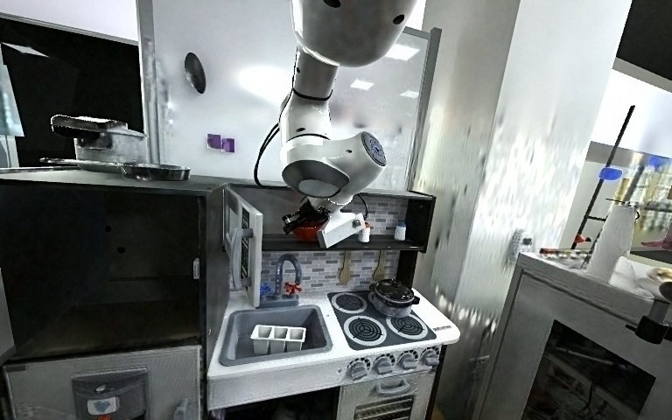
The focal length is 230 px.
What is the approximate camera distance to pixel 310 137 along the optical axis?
0.36 m

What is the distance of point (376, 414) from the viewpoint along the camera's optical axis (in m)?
0.65

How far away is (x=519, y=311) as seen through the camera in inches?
30.57

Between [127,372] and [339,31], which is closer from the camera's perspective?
[339,31]

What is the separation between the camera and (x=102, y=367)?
1.328ft

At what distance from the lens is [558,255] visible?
2.496ft

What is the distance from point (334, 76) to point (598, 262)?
2.803ft

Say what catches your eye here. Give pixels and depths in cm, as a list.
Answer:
- white cone (619, 221): 61.2 cm
- three-compartment container (295, 342): 59.4 cm
- microwave door (241, 256): 40.9 cm
- black pot lid (395, 293): 69.3 cm
- shallow pan (174, 172): 44.9 cm

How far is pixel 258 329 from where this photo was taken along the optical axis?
2.053 ft

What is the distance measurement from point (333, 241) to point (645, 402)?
78.4cm

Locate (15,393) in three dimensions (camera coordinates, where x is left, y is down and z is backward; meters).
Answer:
(0.529, 0.302, -0.381)

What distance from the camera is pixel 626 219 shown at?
23.81 inches

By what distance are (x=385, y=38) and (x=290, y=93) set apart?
0.757 ft

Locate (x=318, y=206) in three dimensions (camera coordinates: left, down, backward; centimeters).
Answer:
(3.5, -0.6, -47.9)

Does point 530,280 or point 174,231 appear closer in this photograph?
point 174,231

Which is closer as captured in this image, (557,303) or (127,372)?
(127,372)

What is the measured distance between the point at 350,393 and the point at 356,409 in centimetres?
6.0

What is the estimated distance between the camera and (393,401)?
0.64m
